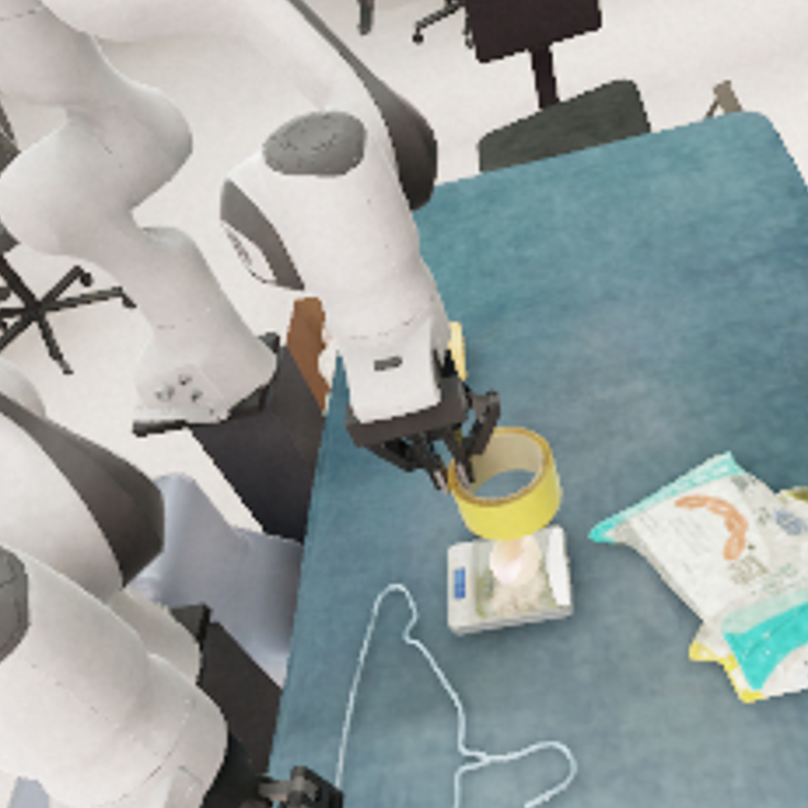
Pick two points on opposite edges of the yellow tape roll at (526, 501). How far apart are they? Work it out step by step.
Actual size ≈ 9.7 cm
Edge pixels: (458, 508), (551, 462)
Apparent size = √((551 - 458)² + (508 - 462)²) = 104 px
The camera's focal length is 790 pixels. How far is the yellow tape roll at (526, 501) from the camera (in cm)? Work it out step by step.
Depth = focal length × actual size / apparent size = 790 × 9.7 / 104 = 73.7 cm
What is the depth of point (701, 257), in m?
1.097
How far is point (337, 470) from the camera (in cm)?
100.6
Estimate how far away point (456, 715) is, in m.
0.748
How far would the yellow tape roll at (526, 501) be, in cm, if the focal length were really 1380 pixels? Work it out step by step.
Depth = focal length × actual size / apparent size = 1380 × 9.7 / 104 = 128.7 cm
